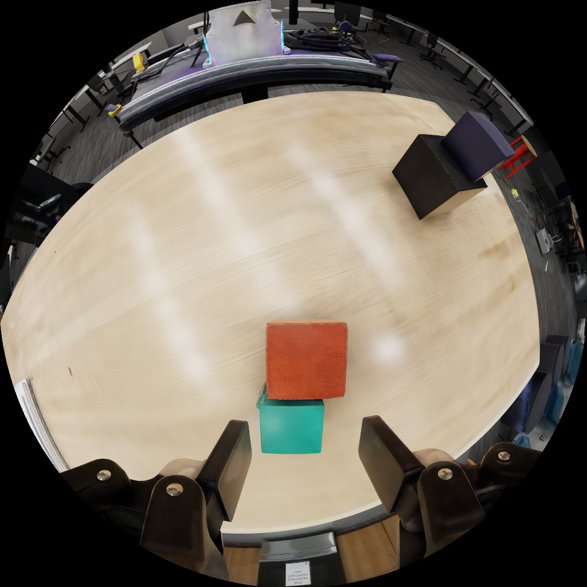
Prompt: check: width of the red-orange block at (298, 359) < 7 cm? Reply YES or NO.
Response: YES

Prompt: Find the depth of the dark blue block at (461, 141). Answer in cm. Reply in plain English.
Response: Looks like 9.7 cm.

Prompt: I need the actual distance from the black block at (430, 194) to the dark blue block at (461, 141), not the on-screen one. Answer in cm. Reply in plain English.
Response: I'd say 6.6 cm.

Prompt: How far is the red-orange block at (298, 359) from where the picture was taken in cm? Reply in plain English.
Response: Somewhere near 11.8 cm.

